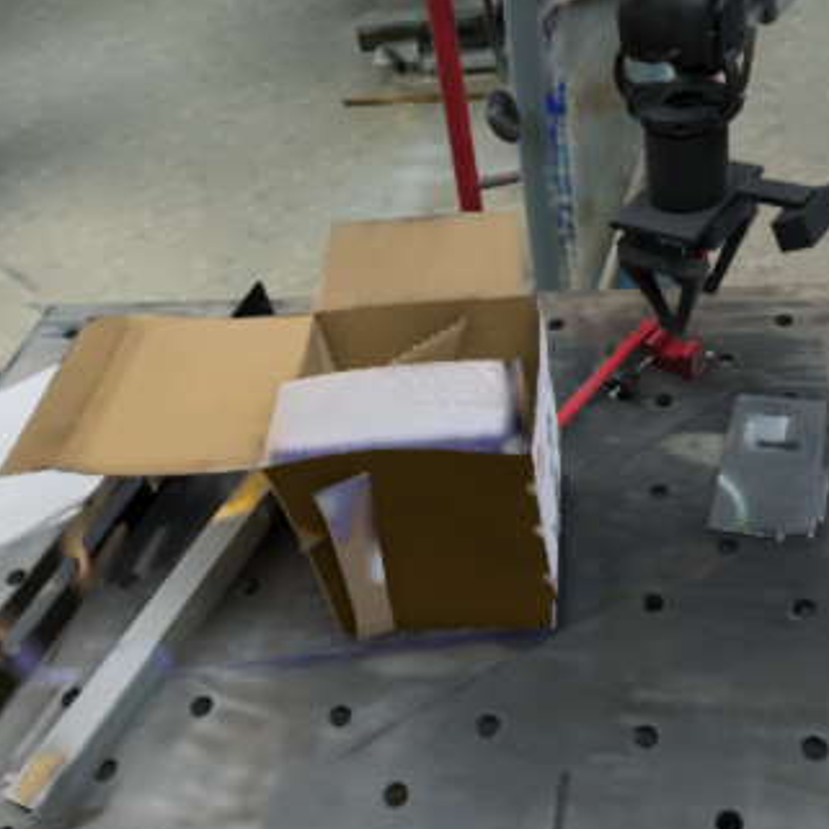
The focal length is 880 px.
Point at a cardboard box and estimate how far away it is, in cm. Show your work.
Pixel: (442, 442)
Edges: (8, 453), (557, 416)
Apparent size = √((557 − 8)² + (453 − 416)²) = 550 px
Real size ≈ 31.9 cm
Depth = focal length × real size ÷ apparent size = 880 × 31.9 ÷ 550 = 51.0 cm
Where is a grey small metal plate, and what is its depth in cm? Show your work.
Pixel: (770, 481)
Edges: (723, 460), (828, 474)
Apparent size = √((828 − 723)² + (474 − 460)²) = 106 px
Real size ≈ 7.7 cm
Depth = focal length × real size ÷ apparent size = 880 × 7.7 ÷ 106 = 63.9 cm
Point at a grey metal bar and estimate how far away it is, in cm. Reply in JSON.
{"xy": [194, 582], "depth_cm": 63.1}
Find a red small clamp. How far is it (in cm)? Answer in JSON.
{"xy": [683, 355], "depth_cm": 71.5}
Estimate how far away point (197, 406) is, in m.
0.528
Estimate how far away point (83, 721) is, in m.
0.570
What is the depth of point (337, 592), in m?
0.584
